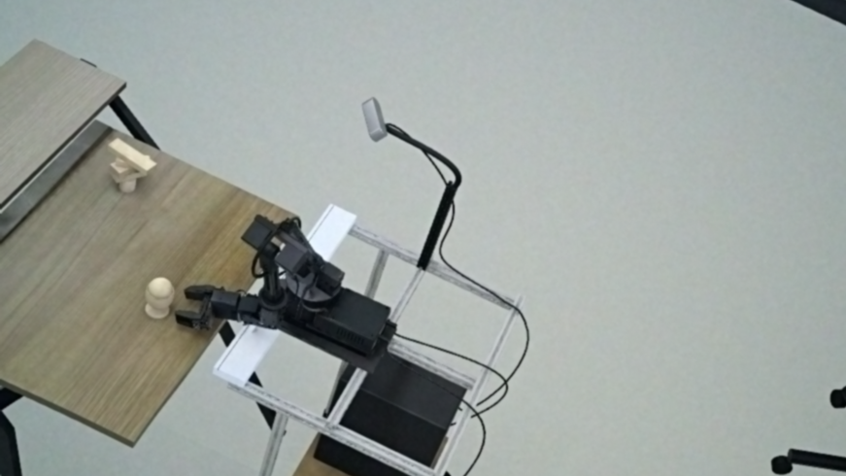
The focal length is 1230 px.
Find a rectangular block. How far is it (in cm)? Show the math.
Position in the image: (125, 149)
Edges: (110, 142), (152, 170)
Size in the image = √((152 − 110)² + (170 − 142)²) = 50 px
True size ≈ 9.8 cm
Depth = focal length × true size / size in the image = 1230 × 9.8 / 50 = 241.1 cm
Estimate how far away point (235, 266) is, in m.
2.330
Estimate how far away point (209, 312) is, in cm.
224.0
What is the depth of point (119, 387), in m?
2.079
